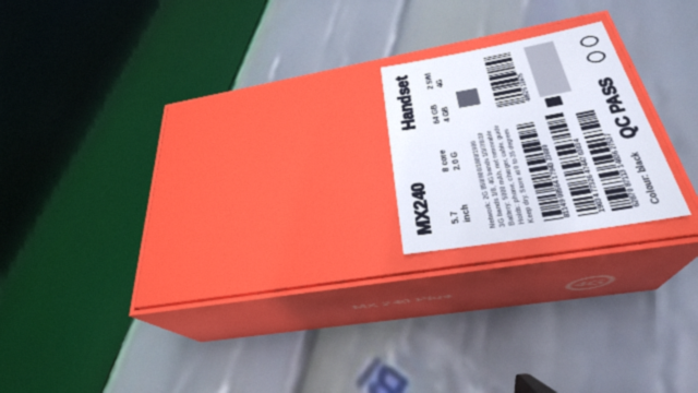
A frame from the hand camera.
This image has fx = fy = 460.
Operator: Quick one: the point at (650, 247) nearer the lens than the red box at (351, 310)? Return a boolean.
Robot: True
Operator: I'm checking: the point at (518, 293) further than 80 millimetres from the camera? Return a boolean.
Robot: True
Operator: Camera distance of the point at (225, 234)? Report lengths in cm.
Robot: 15.8 centimetres.
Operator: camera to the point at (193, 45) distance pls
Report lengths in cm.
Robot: The point at (193, 45) sits about 30.4 centimetres away.
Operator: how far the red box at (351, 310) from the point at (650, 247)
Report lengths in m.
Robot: roughly 0.095 metres
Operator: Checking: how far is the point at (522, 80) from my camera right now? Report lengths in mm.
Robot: About 159 millimetres from the camera.
